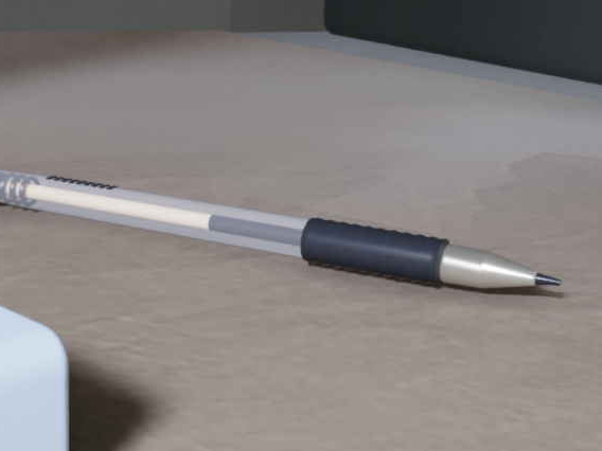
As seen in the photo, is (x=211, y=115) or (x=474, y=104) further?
(x=474, y=104)

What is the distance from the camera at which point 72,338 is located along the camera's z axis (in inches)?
8.24

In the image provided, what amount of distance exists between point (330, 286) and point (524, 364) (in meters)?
0.053

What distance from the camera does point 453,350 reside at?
213mm

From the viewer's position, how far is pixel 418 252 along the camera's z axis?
9.64 inches

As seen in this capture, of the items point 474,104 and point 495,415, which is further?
point 474,104

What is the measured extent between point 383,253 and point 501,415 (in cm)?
6.8

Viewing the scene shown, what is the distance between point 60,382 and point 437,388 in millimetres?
74

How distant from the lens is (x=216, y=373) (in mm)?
197

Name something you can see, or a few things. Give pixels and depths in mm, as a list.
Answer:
- gel pen [432,251]: 244 mm

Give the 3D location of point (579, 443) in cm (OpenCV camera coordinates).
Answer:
(4.3, 3.4, 17.7)

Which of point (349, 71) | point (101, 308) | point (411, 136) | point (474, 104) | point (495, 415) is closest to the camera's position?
point (495, 415)

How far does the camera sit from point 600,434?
18.0cm

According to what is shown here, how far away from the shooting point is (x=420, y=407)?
0.614 feet

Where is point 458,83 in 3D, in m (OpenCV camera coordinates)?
(0.080, -0.072, 0.582)

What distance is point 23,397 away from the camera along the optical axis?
0.461 feet

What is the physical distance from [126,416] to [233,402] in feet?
0.058

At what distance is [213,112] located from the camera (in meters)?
0.456
